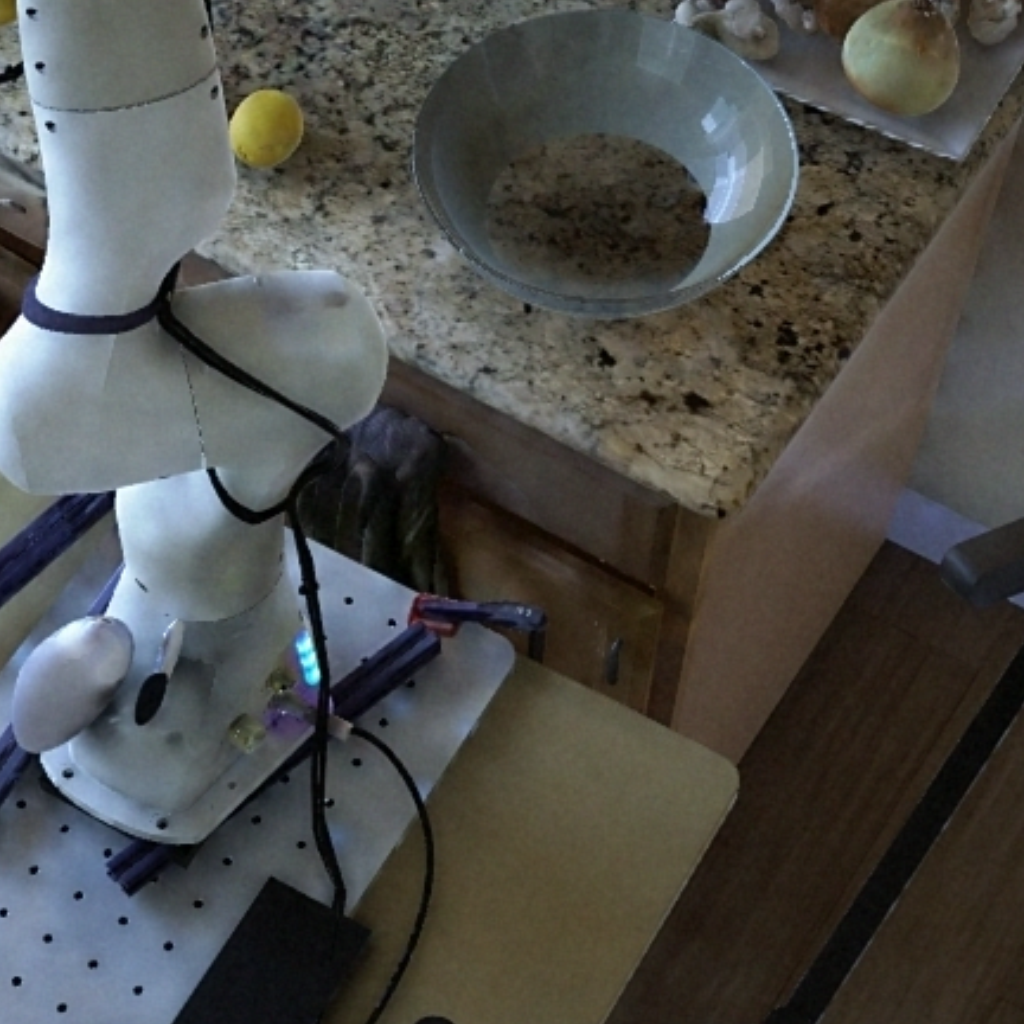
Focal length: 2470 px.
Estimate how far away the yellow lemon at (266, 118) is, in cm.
195.7
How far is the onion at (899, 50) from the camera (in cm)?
194.2
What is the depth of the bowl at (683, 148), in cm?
188.1
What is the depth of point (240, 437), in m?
1.500
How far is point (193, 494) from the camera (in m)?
1.592
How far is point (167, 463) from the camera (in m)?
1.502
